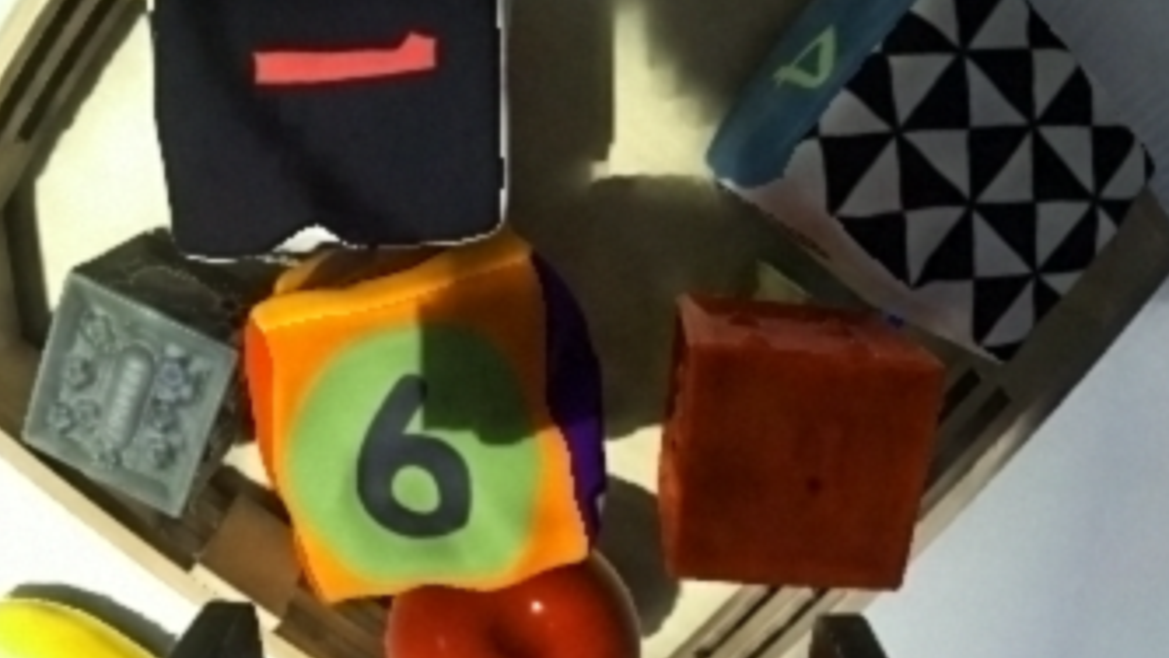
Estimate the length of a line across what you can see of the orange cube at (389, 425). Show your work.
True size ~ 8.4 cm
Edges: (259, 455), (601, 377)
Apparent size = sqrt((601 - 259)**2 + (455 - 377)**2) = 351 px
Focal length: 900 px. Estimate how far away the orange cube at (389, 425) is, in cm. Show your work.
Distance from the camera = focal length * true size / apparent size = 900 * 8.4 / 351 = 21.5 cm
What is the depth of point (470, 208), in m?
0.186
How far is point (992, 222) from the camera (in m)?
0.193
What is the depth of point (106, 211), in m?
0.250
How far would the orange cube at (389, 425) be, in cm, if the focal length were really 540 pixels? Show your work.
Distance from the camera = focal length * true size / apparent size = 540 * 8.4 / 351 = 12.9 cm
